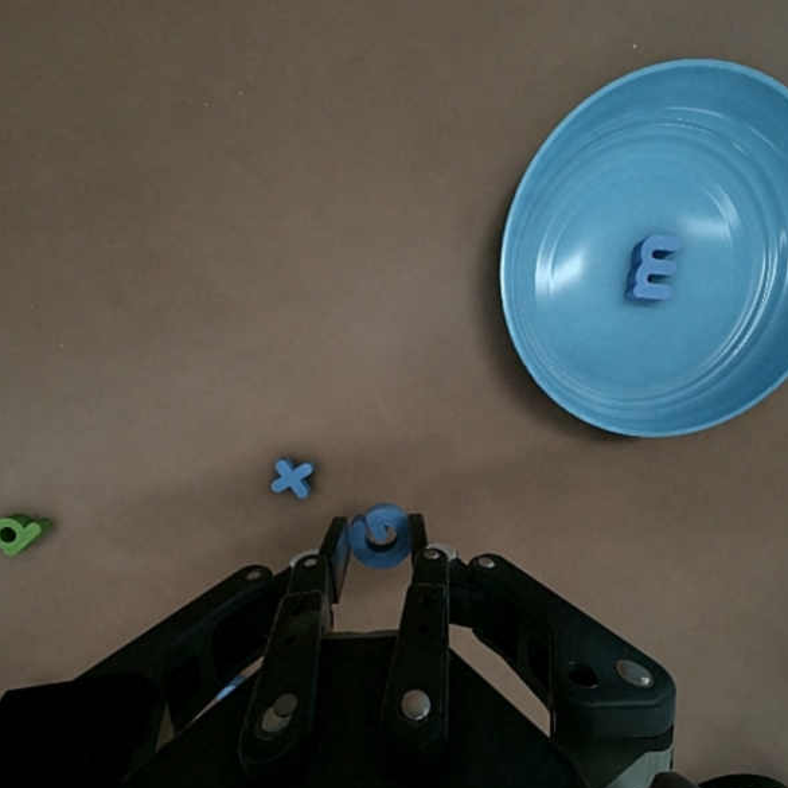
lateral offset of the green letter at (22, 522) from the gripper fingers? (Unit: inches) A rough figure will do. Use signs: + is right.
-10

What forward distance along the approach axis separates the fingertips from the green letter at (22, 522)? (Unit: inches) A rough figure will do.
2

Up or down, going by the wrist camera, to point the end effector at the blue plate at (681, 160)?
up

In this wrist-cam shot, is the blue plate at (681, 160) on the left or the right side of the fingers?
right

